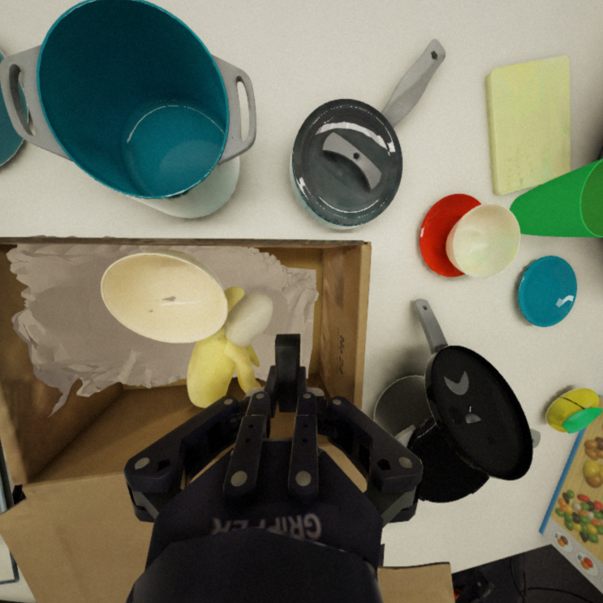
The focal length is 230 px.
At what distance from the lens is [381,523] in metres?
0.083

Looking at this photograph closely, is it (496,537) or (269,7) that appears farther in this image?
(496,537)

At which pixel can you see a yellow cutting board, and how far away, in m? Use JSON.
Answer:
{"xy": [513, 127], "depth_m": 0.270}

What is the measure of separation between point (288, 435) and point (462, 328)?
0.903ft

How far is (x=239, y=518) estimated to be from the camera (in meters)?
0.082

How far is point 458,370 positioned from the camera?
0.814 feet

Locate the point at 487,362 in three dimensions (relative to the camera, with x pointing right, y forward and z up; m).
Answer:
(0.212, 0.256, -0.070)

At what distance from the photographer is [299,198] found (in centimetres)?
23.7

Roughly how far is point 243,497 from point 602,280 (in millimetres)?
553

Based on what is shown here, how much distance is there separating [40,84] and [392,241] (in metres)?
0.306

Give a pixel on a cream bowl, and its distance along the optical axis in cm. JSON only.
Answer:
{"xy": [163, 271], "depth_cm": 18.9}

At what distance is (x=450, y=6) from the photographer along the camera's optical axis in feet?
0.813

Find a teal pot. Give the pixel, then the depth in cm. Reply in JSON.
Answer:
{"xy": [93, 98], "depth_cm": 17.9}

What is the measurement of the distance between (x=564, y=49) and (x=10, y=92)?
21.25 inches

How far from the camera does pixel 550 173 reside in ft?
0.941

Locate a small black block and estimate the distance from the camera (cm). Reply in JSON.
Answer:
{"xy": [290, 367], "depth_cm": 16.8}

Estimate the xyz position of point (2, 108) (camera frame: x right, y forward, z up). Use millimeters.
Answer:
(-235, 188, 152)

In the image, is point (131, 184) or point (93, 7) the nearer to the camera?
point (93, 7)

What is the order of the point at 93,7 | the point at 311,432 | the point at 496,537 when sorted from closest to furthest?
1. the point at 311,432
2. the point at 93,7
3. the point at 496,537

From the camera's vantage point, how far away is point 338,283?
8.04 inches

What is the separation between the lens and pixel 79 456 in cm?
17.1
